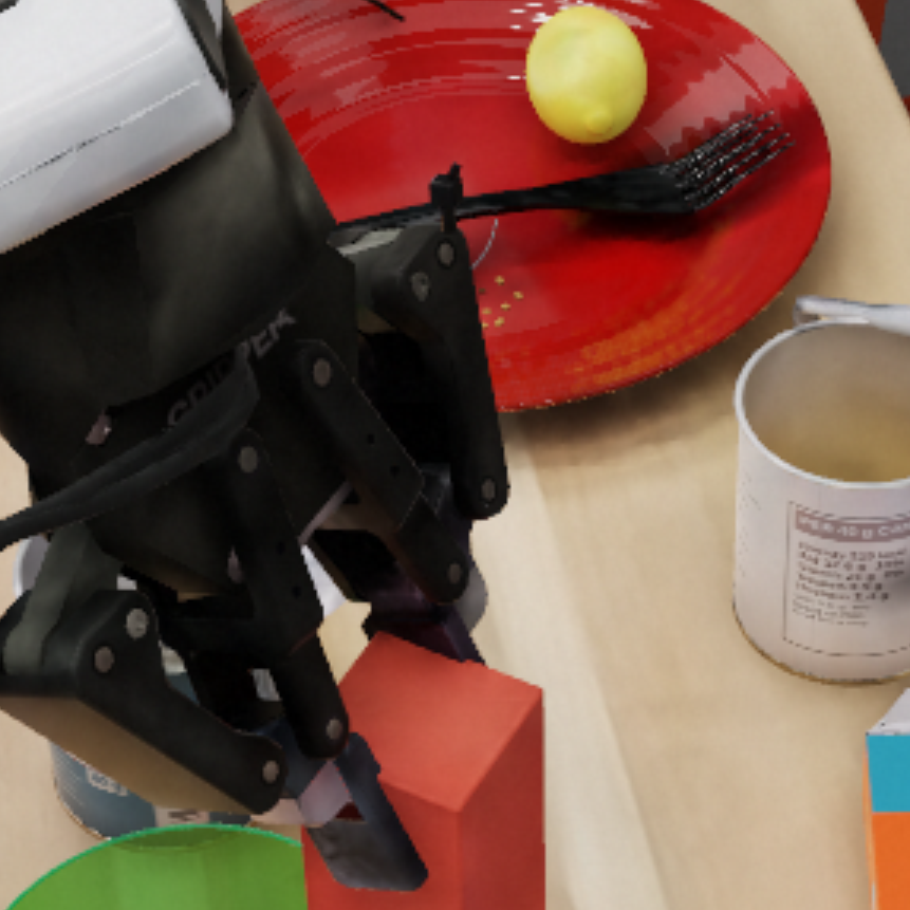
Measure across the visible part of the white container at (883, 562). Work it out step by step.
True size ≈ 11.9 cm
Edge pixels: (842, 684), (884, 304)
Apparent size = √((884 − 842)² + (684 − 304)²) = 382 px
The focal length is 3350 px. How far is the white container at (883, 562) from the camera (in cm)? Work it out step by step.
Depth = focal length × true size / apparent size = 3350 × 11.9 / 382 = 104.4 cm
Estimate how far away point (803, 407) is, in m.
1.07
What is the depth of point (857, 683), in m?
1.05
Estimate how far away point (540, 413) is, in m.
1.15
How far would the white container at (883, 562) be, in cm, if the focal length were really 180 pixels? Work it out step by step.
Depth = focal length × true size / apparent size = 180 × 11.9 / 382 = 5.6 cm
